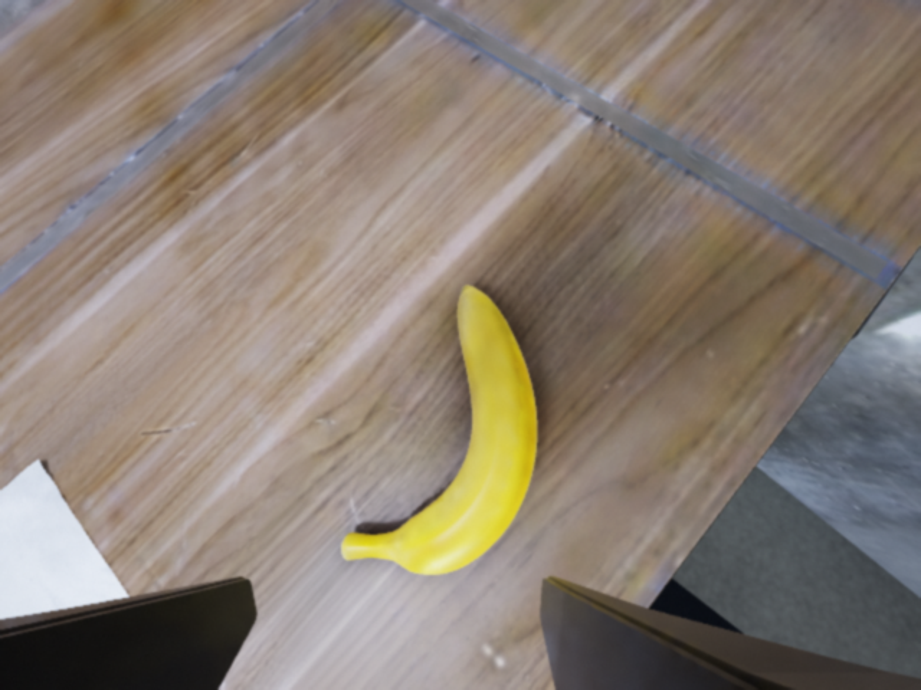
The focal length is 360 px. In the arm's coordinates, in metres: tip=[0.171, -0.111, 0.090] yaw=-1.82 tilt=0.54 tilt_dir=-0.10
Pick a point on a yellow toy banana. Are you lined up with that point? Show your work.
Yellow toy banana: pixel (484, 475)
Where the gripper would land: (450, 512)
Gap right in the picture: about 0.017 m
Gap up in the picture: about 0.018 m
Picture right, in the arm's axes = (cos(yaw), sin(yaw)) = (cos(-1.82), sin(-1.82)) = (-0.247, -0.969)
Picture up, in the arm's axes = (-sin(yaw), cos(yaw)) = (0.969, -0.247)
Move = gap right * picture right + gap up * picture up = 0.017 * (-0.247, -0.969) + 0.018 * (0.969, -0.247) = (0.013, -0.021) m
Goal = tip + move = (0.171, -0.111) + (0.013, -0.021) = (0.184, -0.132) m
Length of the move = sqrt(0.013^2 + (-0.021)^2) = 0.025 m
Lined up (within 0.02 m)? 0.025 >= 0.02, so no
